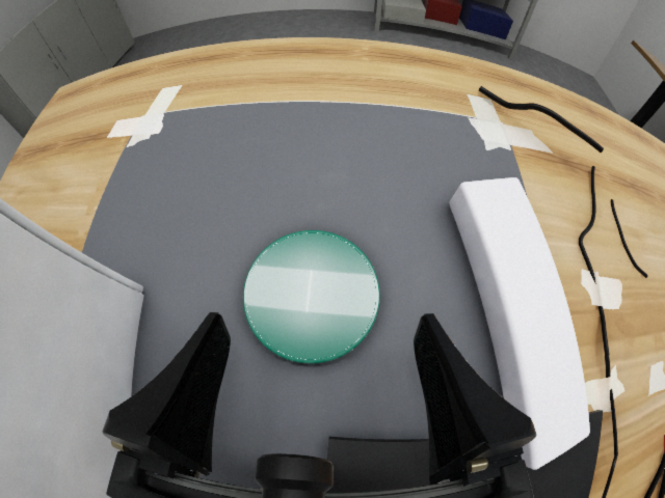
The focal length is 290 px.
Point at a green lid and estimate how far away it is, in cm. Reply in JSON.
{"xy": [297, 301], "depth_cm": 17.6}
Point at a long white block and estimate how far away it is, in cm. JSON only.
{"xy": [557, 386], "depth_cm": 12.9}
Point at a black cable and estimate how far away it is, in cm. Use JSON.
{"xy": [580, 239], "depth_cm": 19.5}
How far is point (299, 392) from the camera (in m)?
0.162
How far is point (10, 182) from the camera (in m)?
0.246
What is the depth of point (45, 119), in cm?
29.5
